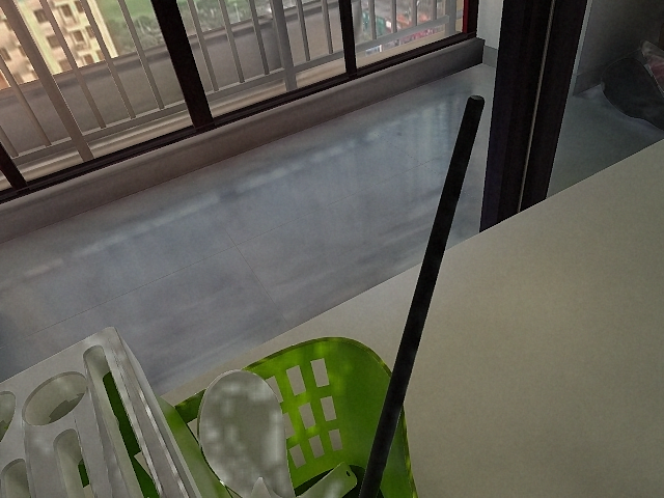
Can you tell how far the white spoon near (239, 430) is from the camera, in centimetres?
22.7 centimeters, roughly.
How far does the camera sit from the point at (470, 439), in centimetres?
I'd say 31.9 centimeters.
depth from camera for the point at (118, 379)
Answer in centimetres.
That's 15.4 centimeters.
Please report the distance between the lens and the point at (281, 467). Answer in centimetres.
The camera is 23.4 centimeters from the point at (281, 467).
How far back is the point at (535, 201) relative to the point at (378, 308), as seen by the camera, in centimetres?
By about 42.0 centimeters.
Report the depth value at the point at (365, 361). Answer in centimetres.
Close to 22.8 centimeters.
